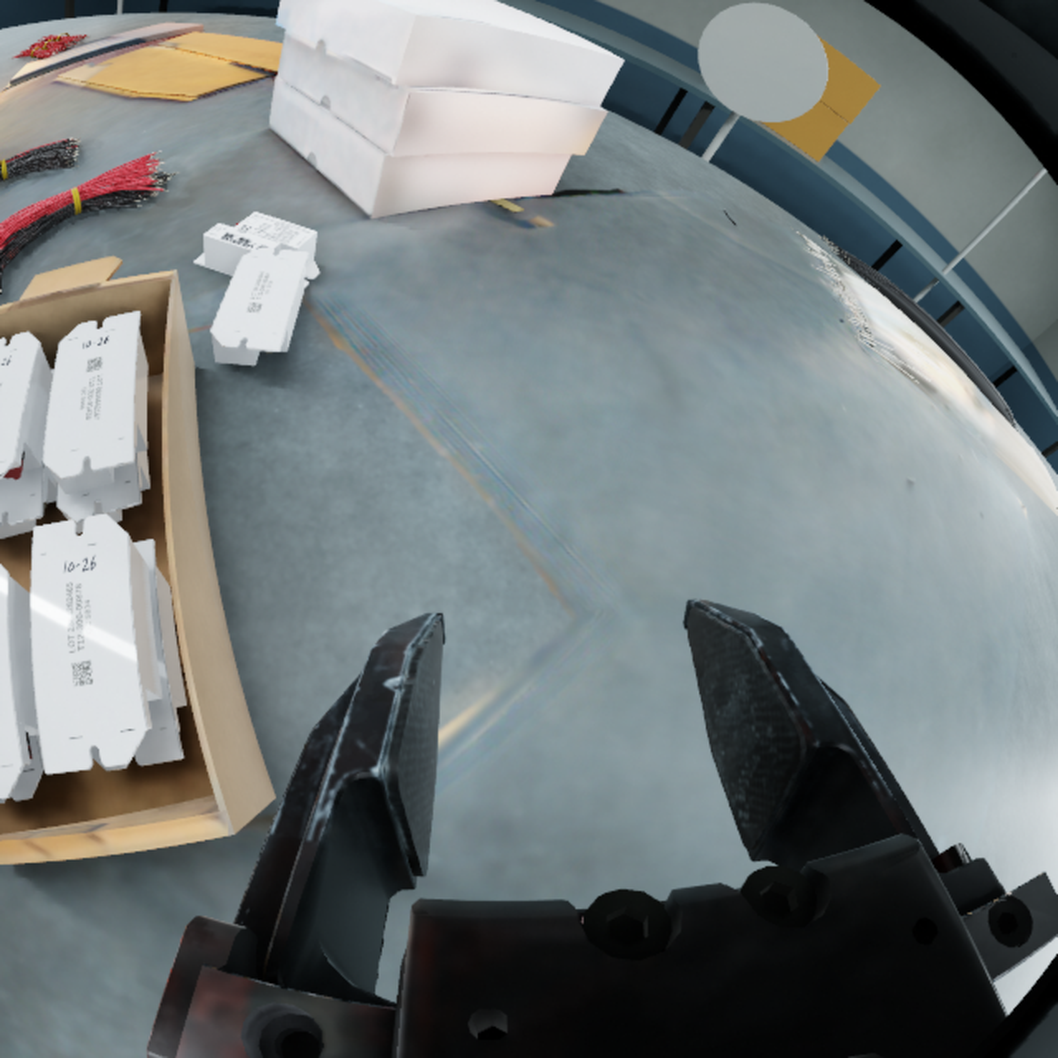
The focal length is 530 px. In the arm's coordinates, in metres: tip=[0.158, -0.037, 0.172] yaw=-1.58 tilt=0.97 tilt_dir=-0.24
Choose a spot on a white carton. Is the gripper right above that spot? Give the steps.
White carton: at (367, 98)
Spot straight below the gripper: (437, 706)
Gap right in the picture ≈ -0.110 m
Gap up in the picture ≈ 0.371 m
Picture right, in the arm's axes = (cos(yaw), sin(yaw)) = (cos(-1.58), sin(-1.58)) = (-0.009, -1.000)
Picture up, in the arm's axes = (-sin(yaw), cos(yaw)) = (1.000, -0.009)
Move = gap right · picture right + gap up · picture up = -0.110 · (-0.009, -1.000) + 0.371 · (1.000, -0.009) = (0.372, 0.107) m
Goal = tip + move = (0.158, -0.037) + (0.372, 0.107) = (0.530, 0.070) m
Length of the move = √(0.372² + 0.107²) = 0.387 m
Lined up (within 0.02 m)? 0.387 ≥ 0.02, so no
